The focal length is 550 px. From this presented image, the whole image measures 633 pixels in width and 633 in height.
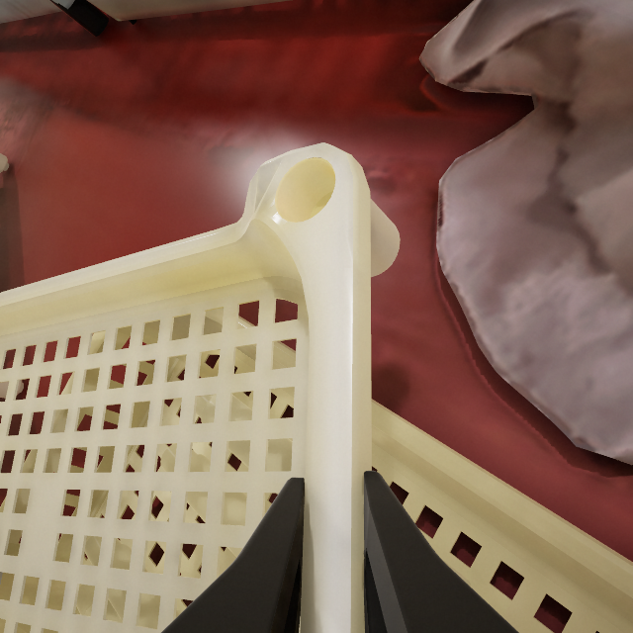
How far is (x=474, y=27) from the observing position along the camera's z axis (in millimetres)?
241

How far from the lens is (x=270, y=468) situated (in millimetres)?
213

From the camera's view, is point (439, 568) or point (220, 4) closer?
point (439, 568)

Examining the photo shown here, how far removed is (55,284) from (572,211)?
0.20 metres

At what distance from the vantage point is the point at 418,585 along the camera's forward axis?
0.223 feet

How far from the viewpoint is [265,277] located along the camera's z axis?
18.0 centimetres

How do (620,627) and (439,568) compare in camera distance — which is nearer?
(439,568)

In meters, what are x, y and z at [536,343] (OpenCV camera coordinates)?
(0.077, 0.010, 0.193)

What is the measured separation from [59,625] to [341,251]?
0.533ft

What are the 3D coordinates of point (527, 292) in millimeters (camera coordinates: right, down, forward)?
(77, -9, 200)

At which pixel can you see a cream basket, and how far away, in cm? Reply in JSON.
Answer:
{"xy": [307, 214], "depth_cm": 14.6}

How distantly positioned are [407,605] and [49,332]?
21.6cm

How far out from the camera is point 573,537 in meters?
0.15

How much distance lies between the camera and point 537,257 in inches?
7.95

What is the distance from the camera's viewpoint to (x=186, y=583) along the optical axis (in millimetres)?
163

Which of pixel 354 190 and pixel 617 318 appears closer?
pixel 354 190

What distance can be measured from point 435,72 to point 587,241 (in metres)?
0.12

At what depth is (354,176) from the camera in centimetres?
12.5
